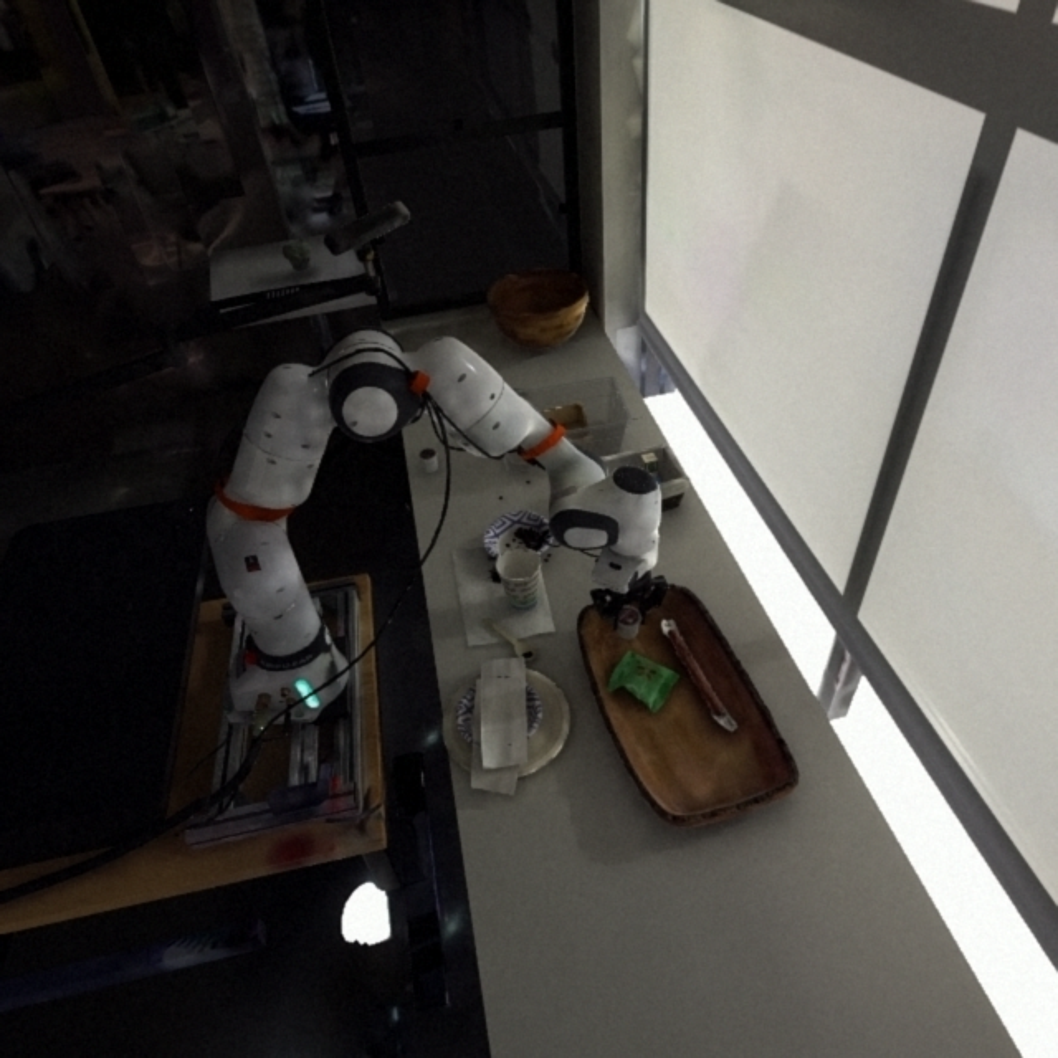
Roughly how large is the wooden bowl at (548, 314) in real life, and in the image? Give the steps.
True size ~ 27.4 cm
Edges: (489, 308), (584, 308)
Size in pixels = 584 - 489 = 95 px
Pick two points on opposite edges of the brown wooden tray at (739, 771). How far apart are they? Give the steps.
True size ~ 26.5 cm
Edges: (611, 738), (746, 671)
Size in pixels = sqrt((746 - 611)**2 + (738 - 671)**2) = 151 px
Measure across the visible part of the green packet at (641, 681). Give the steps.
True size ~ 10.4 cm
Edges: (615, 669), (667, 694)
Size in pixels = sqrt((667 - 615)**2 + (694 - 669)**2) = 58 px
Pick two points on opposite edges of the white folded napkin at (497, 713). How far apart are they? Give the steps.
True size ~ 7.6 cm
Edges: (481, 713), (525, 713)
Size in pixels = 525 - 481 = 44 px
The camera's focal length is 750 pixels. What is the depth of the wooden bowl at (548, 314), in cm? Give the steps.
Depth = focal length * true size / size in pixels = 750 * 27.4 / 95 = 216.3 cm
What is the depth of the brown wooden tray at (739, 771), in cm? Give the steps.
Depth = focal length * true size / size in pixels = 750 * 26.5 / 151 = 131.6 cm
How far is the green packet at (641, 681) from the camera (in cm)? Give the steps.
Depth = focal length * true size / size in pixels = 750 * 10.4 / 58 = 134.5 cm
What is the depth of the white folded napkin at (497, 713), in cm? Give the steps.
Depth = focal length * true size / size in pixels = 750 * 7.6 / 44 = 129.5 cm
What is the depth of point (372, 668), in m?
1.448
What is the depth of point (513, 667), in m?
1.389
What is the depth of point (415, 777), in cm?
212.6
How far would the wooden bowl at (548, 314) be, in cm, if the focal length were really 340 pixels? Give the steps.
Depth = focal length * true size / size in pixels = 340 * 27.4 / 95 = 98.1 cm
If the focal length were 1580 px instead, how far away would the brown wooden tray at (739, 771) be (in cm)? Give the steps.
Depth = focal length * true size / size in pixels = 1580 * 26.5 / 151 = 277.3 cm
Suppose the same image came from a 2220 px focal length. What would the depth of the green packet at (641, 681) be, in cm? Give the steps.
Depth = focal length * true size / size in pixels = 2220 * 10.4 / 58 = 398.1 cm
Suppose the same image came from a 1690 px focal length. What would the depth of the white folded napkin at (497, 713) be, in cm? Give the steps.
Depth = focal length * true size / size in pixels = 1690 * 7.6 / 44 = 291.9 cm
